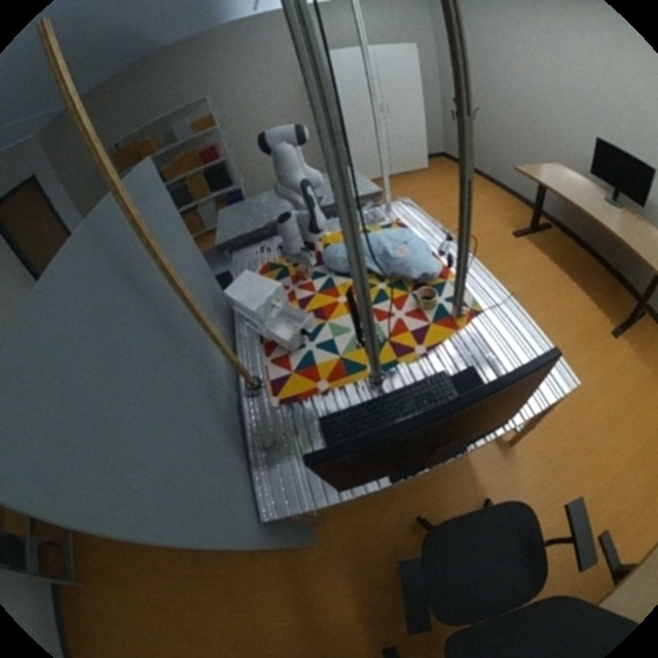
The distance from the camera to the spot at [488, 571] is 0.695 meters.
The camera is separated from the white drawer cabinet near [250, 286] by 1.177 meters.
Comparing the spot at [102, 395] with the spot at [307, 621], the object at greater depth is the spot at [307, 621].
